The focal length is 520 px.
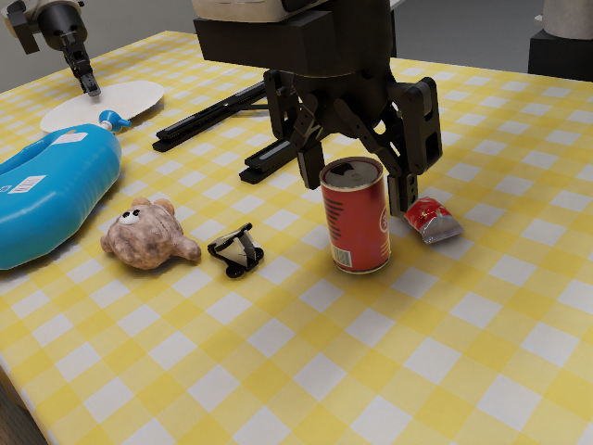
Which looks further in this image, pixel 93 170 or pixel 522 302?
pixel 93 170

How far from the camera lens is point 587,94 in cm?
63.3

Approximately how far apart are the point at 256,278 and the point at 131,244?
4.77 inches

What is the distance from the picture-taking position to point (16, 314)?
18.59 inches

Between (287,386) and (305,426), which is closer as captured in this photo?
(305,426)

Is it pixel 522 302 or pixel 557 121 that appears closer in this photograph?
pixel 522 302

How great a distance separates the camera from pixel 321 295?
42.3 cm

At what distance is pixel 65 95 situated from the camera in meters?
1.014

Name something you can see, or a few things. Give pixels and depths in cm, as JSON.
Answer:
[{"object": "plush keychain", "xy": [134, 237], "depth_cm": 46.9}, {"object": "blue detergent bottle", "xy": [31, 201], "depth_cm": 51.6}, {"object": "red drink can", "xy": [339, 179], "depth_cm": 40.4}, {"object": "red candy wrapper", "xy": [422, 213], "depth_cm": 45.8}, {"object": "black folding laptop stand", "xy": [198, 122], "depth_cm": 73.2}, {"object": "black staple remover", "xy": [226, 251], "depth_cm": 47.0}]

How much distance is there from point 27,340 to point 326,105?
1.051 ft

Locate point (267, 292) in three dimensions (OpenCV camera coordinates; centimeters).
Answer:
(-2.5, 5.9, 43.8)

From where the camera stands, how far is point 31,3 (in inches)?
35.45

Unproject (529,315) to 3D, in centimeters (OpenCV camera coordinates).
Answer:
(16.7, 6.7, 36.8)

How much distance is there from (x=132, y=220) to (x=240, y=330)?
6.11 inches

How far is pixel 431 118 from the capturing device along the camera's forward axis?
33.4cm

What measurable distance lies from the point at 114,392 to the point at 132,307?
0.092 m

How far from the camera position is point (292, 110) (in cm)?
43.0

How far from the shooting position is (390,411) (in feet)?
1.073
